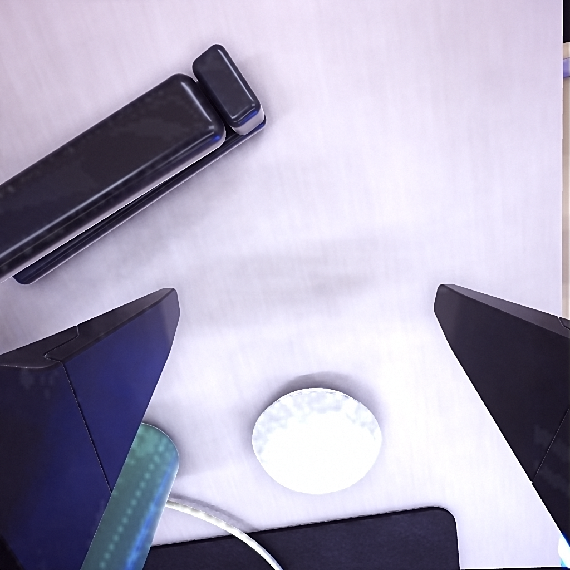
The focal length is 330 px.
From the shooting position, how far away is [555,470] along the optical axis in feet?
0.23

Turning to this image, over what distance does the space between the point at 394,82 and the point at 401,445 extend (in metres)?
0.16

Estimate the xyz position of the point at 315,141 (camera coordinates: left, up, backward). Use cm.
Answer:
(-1.1, 5.4, -12.2)

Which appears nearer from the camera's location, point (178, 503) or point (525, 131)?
point (525, 131)

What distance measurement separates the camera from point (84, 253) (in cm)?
13.6

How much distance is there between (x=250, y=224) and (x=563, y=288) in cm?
37.1

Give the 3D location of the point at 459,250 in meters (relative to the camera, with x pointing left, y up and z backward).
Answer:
(-0.071, 0.014, -0.133)

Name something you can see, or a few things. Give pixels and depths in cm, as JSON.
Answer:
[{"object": "off-white cable", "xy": [219, 522], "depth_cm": 17.0}, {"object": "white round disc", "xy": [309, 426], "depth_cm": 13.0}, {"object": "stapler", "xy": [147, 134], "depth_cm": 9.5}]

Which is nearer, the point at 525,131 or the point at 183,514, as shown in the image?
the point at 525,131

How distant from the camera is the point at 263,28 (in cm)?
11.2

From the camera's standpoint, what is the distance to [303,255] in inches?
5.30

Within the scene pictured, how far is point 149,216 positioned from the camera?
131 millimetres

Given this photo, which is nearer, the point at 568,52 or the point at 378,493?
the point at 378,493

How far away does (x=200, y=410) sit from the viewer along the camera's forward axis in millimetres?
157

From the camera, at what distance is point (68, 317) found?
0.14 m

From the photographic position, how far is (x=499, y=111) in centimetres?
11.8

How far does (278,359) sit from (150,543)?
0.280ft

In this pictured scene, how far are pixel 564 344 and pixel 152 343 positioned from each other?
96 mm
